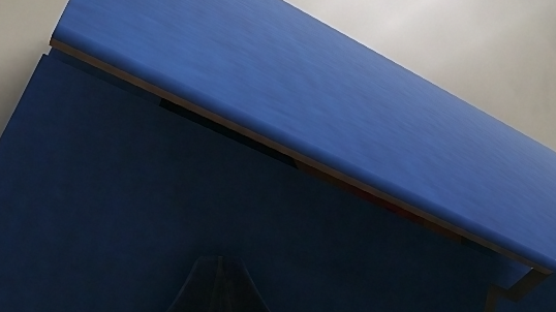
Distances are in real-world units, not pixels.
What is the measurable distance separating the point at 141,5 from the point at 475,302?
0.467ft

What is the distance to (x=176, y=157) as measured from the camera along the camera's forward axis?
130 mm

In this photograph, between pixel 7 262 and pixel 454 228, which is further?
pixel 7 262

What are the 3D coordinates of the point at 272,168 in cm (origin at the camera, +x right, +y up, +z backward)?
(-0.2, -0.4, -14.3)

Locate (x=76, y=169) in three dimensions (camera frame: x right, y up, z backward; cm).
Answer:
(-4.8, -0.3, -11.6)

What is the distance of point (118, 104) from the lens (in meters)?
0.13

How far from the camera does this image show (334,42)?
139 millimetres

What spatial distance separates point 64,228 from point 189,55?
69mm

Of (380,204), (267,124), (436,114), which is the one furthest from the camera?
(380,204)

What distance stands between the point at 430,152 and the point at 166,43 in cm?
4.9

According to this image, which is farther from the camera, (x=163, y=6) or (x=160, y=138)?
(x=160, y=138)

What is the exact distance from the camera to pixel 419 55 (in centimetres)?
28.1

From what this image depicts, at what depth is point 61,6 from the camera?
19.0cm

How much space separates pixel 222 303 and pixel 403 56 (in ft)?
0.69

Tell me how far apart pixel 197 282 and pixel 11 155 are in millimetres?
53

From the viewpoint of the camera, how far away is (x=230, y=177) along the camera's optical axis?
136 millimetres

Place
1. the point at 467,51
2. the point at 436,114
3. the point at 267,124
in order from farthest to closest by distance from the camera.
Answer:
the point at 467,51 → the point at 436,114 → the point at 267,124

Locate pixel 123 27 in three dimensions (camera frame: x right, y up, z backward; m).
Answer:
(-0.018, 0.015, -0.058)

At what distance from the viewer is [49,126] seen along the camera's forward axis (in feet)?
0.38

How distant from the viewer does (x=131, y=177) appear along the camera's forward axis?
0.12 meters

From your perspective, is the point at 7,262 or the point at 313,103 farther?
the point at 7,262

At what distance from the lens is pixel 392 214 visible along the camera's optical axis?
0.16m

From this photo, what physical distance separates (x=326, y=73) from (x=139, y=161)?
0.178ft
